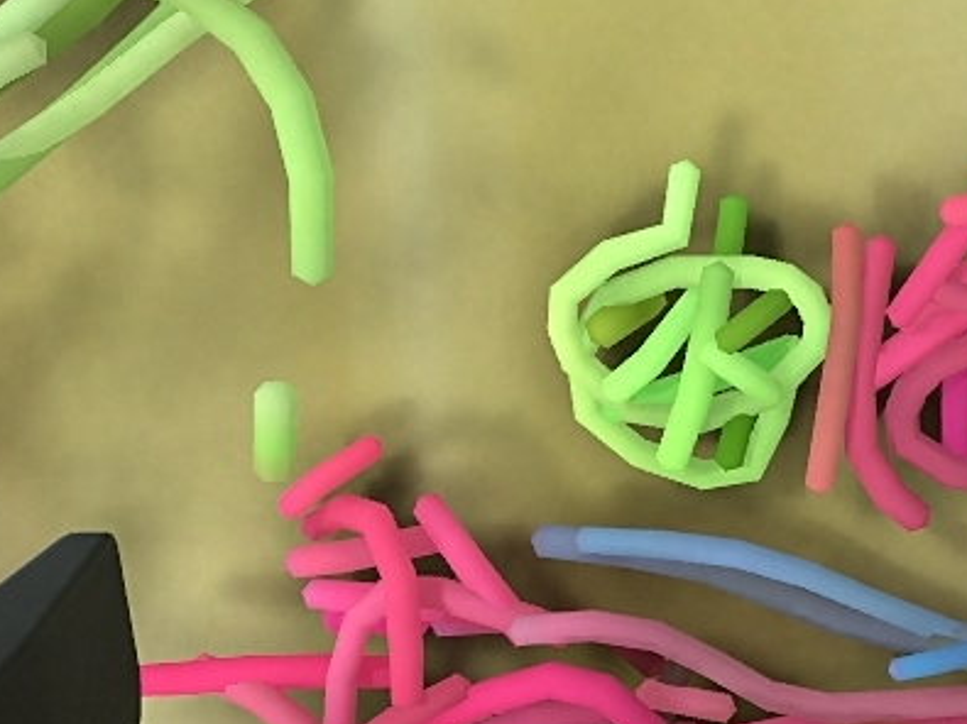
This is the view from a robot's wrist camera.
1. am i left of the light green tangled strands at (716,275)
Yes.
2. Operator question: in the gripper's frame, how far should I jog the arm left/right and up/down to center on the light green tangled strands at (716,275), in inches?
The in-plane displacement from the gripper axis to the light green tangled strands at (716,275) amounts to 0.8 in right and 2.5 in down.
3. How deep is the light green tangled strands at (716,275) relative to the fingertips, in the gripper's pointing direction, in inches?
The gripper's remaining advance to be level with the light green tangled strands at (716,275) is 5.5 in.
